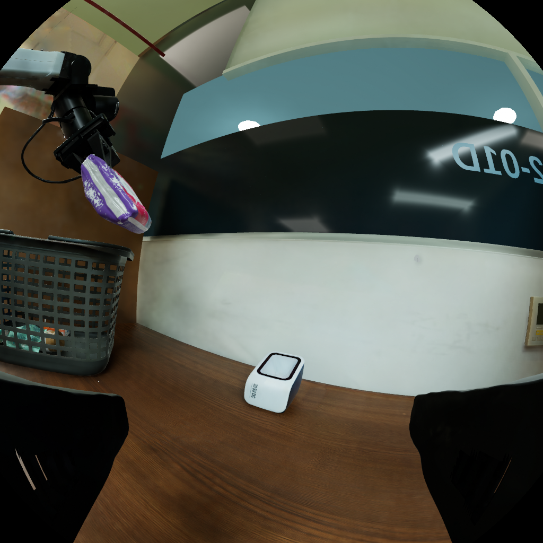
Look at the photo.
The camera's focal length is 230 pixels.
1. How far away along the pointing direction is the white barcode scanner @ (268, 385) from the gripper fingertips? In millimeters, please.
It's 356 mm.
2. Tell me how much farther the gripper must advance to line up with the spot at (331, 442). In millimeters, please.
255 mm from the fingertips.
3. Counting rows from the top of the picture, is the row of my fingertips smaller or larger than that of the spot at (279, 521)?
The row number is smaller for the fingertips.
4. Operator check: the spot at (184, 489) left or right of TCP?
left
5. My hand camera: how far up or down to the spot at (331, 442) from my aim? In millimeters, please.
About 193 mm down.
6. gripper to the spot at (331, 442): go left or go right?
Right!
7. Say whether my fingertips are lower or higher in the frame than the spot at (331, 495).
In the frame, the fingertips appear higher than the spot at (331, 495).
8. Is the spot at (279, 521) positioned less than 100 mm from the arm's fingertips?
No.
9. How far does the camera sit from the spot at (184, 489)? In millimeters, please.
The camera is 165 mm from the spot at (184, 489).
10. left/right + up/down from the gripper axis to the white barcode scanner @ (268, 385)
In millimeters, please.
In the gripper frame, pointing the fingers straight at the white barcode scanner @ (268, 385) calls for a shift of 4 mm left and 124 mm down.
